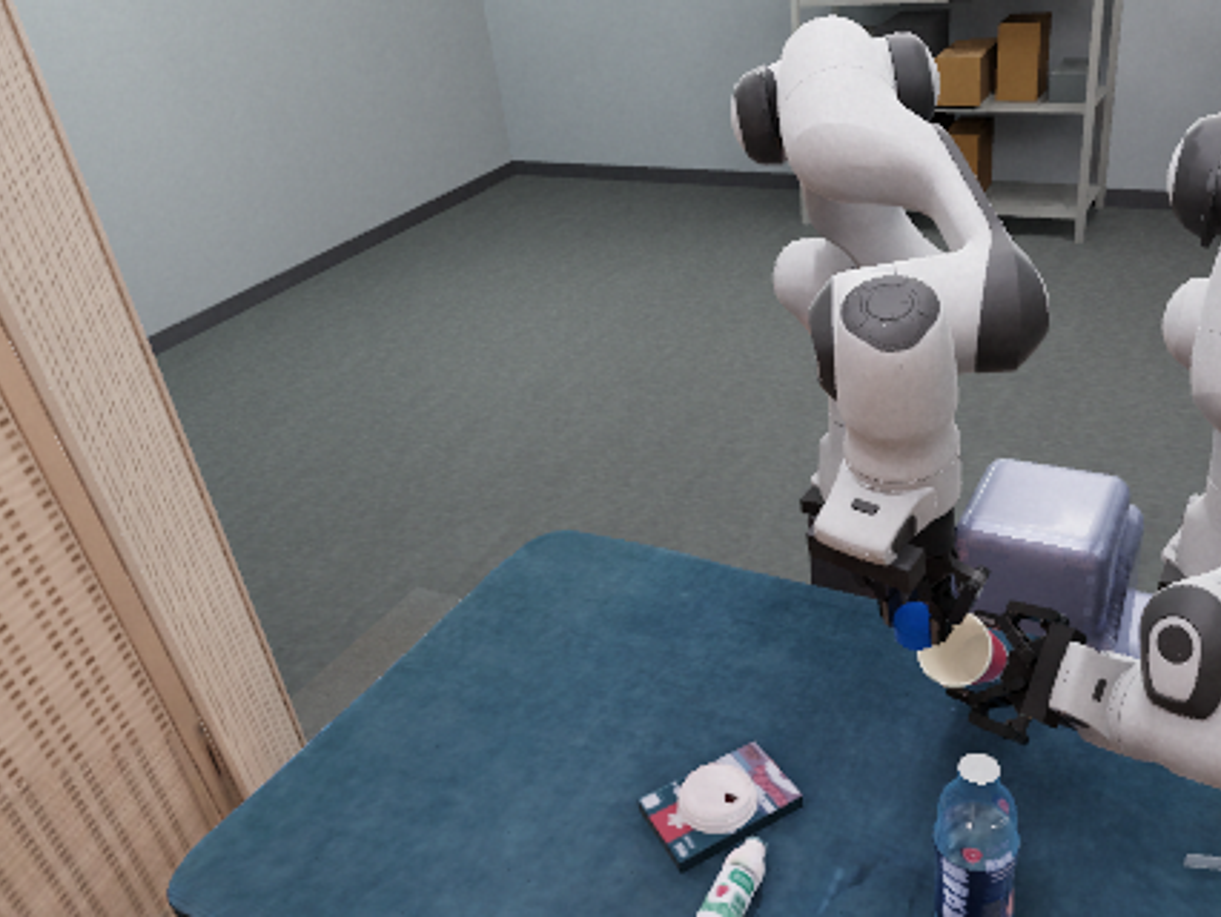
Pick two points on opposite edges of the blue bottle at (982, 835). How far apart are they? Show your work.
Actual size ≈ 7.3 cm
Edges: (932, 835), (1019, 835)
Size in pixels = 1019 − 932 = 87 px
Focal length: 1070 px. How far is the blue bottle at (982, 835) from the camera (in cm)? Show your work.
Depth = focal length × actual size ÷ size in pixels = 1070 × 7.3 ÷ 87 = 89.8 cm
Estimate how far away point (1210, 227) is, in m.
0.914
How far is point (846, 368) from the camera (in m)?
0.753
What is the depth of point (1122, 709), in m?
0.951
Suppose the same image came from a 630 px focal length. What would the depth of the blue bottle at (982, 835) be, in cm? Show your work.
Depth = focal length × actual size ÷ size in pixels = 630 × 7.3 ÷ 87 = 52.9 cm
